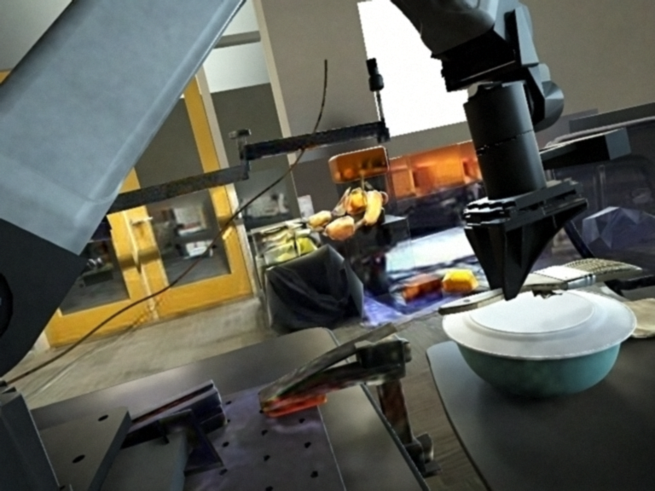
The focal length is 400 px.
Q1. Quick one: depth of the surface at (117, 480) (centimetres)?
A1. 21.2 centimeters.

Q2. From the camera, how far is the paintbrush seen at (604, 272) (centimetres)?
A2. 40.6 centimeters.

Q3. Can you tell how far the surface at (119, 136) is from the camera (centimetres)?
A3. 17.2 centimeters.

Q4. Need to know the nearer one: the surface at (484, 104) or the surface at (589, 465).
A4. The surface at (589, 465).

Q5. Let me know the depth of the surface at (515, 28). Answer in centimetres.
A5. 35.4 centimeters.

Q6. Please report the distance between the lens and the surface at (510, 121). Answer in centimetres.
A6. 38.0 centimeters.

Q7. Quick check: how far is the surface at (515, 28) from the paintbrush seen at (604, 272) (centimetres)?
A7. 25.3 centimeters.

